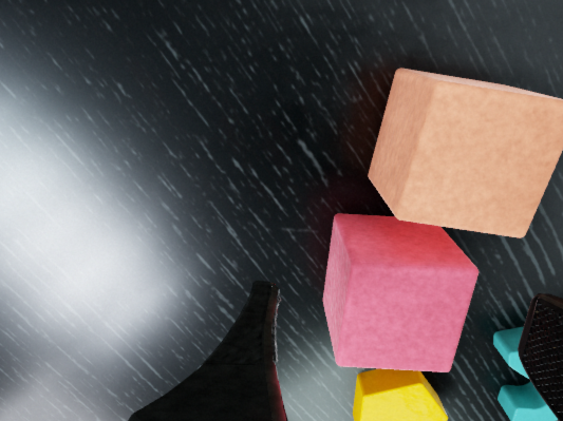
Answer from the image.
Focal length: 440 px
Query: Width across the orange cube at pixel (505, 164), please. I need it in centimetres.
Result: Somewhere near 4.5 centimetres.
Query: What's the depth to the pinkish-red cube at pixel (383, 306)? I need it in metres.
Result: Estimated at 0.123 metres.
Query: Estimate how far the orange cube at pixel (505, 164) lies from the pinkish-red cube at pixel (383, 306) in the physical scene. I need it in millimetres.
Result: Just about 48 millimetres.
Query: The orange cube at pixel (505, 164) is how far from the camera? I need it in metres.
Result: 0.106 metres, roughly.
